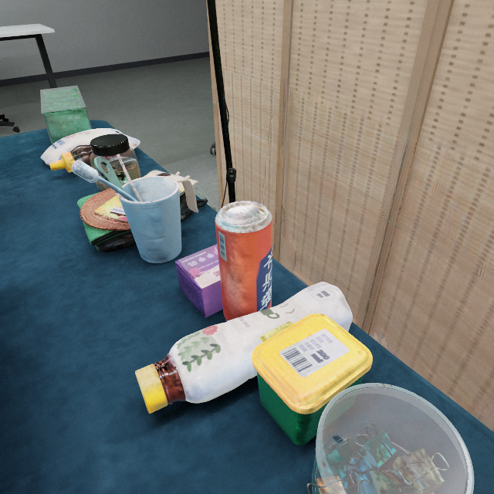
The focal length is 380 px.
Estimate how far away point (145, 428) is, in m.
0.35
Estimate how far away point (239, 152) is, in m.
1.68
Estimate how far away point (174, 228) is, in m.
0.52
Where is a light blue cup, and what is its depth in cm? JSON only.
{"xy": [154, 229], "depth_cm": 50.6}
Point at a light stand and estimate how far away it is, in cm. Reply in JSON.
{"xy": [231, 190], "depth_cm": 117.0}
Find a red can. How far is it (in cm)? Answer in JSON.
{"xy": [235, 232], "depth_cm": 35.4}
